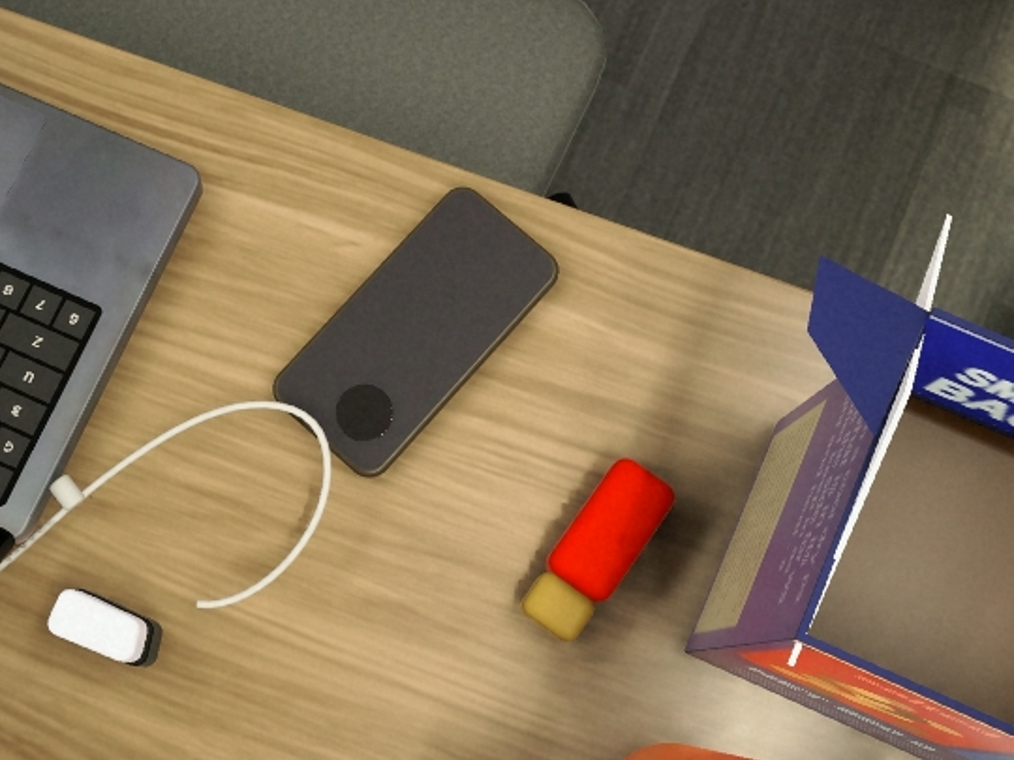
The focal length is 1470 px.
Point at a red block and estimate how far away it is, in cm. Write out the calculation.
Position in the image: (599, 565)
Endpoints: (542, 628), (651, 472)
Apparent size = √((651 - 542)² + (628 - 472)²) = 190 px
Real size ≈ 9.4 cm
Distance from the camera = focal length × real size / apparent size = 1470 × 9.4 / 190 = 72.7 cm
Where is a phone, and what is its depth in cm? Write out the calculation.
Position in the image: (483, 265)
Endpoints: (364, 283), (469, 378)
Apparent size = √((469 - 364)² + (378 - 283)²) = 142 px
Real size ≈ 7.5 cm
Distance from the camera = focal length × real size / apparent size = 1470 × 7.5 / 142 = 77.6 cm
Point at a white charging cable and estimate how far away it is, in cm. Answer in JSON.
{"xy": [64, 485], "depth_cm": 75.0}
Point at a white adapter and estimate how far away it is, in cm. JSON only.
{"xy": [109, 637], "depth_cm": 69.3}
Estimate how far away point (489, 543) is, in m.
0.757
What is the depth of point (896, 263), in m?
1.498
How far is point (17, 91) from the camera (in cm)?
79.2
